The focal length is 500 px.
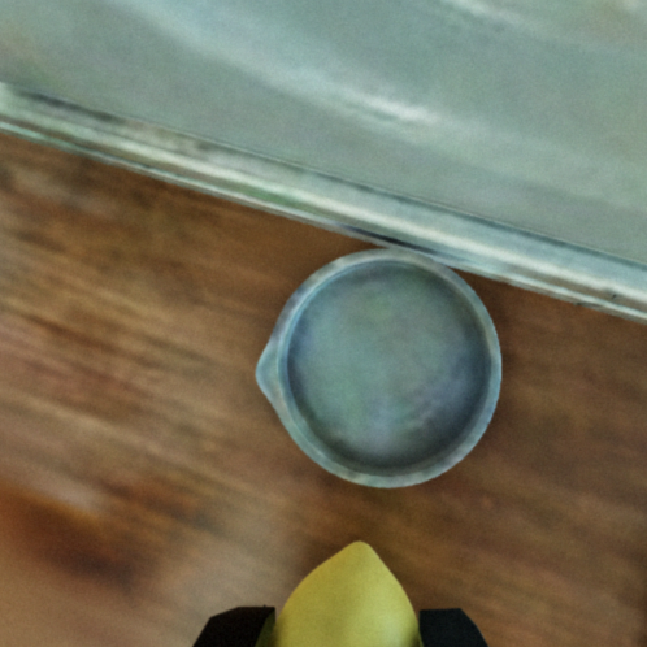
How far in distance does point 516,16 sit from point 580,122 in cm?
2.4

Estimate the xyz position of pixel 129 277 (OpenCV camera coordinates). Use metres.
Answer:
(-0.070, -0.021, 0.192)

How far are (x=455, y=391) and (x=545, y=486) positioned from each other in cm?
5.1

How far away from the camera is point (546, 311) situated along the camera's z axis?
0.168 meters

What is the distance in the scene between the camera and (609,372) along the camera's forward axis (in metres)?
0.165

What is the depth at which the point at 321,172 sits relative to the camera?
138 mm

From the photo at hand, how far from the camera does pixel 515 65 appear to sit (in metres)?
0.087

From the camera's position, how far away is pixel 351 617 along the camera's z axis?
0.129 m

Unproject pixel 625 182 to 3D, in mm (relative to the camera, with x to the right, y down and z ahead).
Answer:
(59, -28, 87)

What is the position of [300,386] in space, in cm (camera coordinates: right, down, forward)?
(-0.5, 1.6, 15.5)

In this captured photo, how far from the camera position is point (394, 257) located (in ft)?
0.474

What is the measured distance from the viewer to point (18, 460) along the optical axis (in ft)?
0.641

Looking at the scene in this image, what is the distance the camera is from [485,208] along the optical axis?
12.2cm

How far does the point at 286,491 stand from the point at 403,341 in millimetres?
68

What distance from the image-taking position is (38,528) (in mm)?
193
